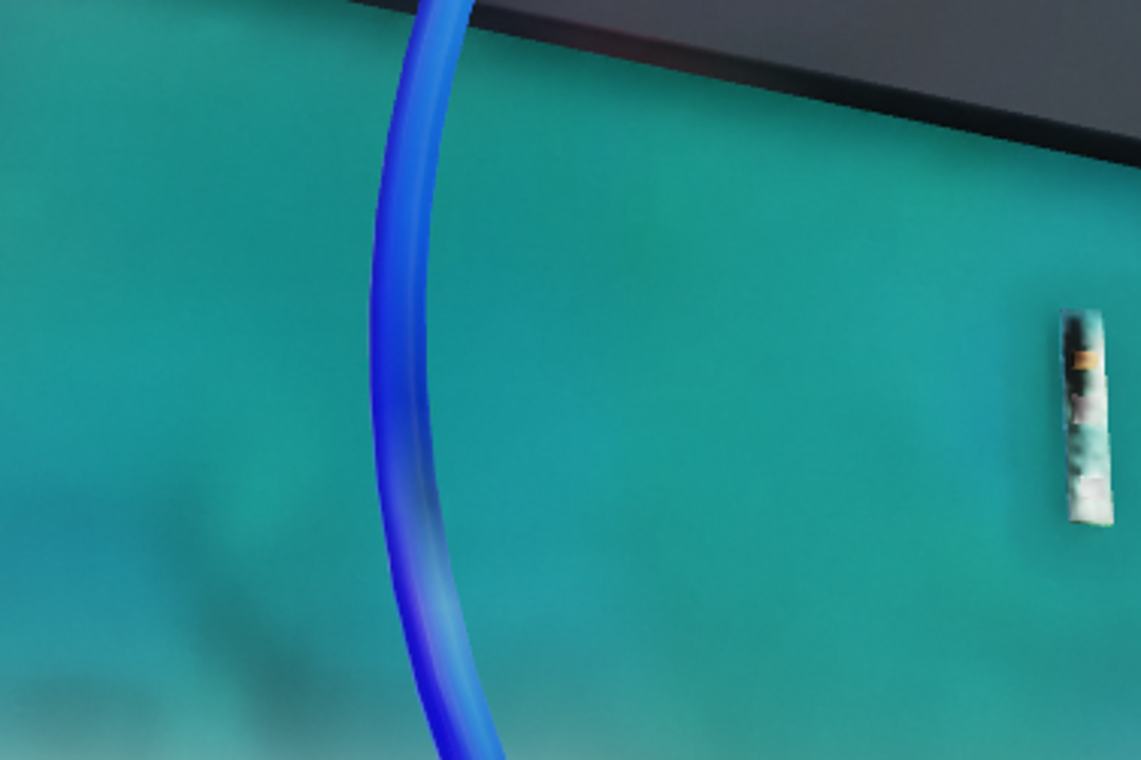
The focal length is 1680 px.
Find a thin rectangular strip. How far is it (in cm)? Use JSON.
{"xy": [1075, 380], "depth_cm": 19.4}
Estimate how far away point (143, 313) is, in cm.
20.5
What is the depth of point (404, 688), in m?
0.188
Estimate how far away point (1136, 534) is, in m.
0.190
